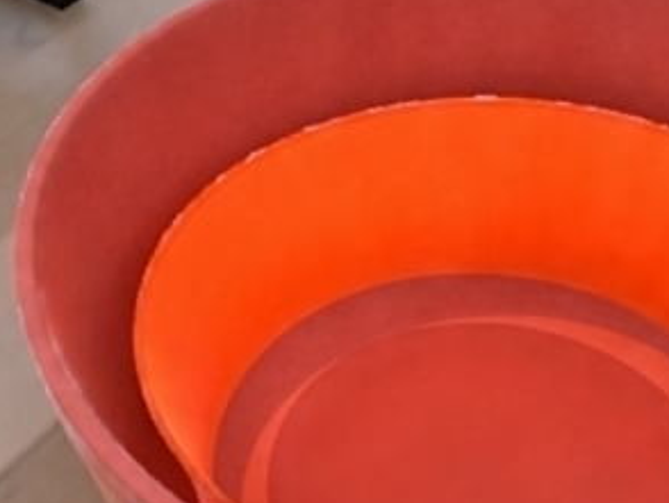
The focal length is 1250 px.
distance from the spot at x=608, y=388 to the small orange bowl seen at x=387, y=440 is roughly 4.5 centimeters
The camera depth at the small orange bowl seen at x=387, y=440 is 23.3 centimeters.
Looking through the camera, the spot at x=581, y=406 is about 23.9 centimeters away.
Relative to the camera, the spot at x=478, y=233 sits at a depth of 25.7 centimeters.
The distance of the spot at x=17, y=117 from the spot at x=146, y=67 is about 11.3 centimeters.
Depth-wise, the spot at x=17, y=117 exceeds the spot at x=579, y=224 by 6.7 centimeters.
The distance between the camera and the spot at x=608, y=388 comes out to 24.3 centimeters.
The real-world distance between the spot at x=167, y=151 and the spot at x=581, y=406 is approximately 9.1 centimeters.
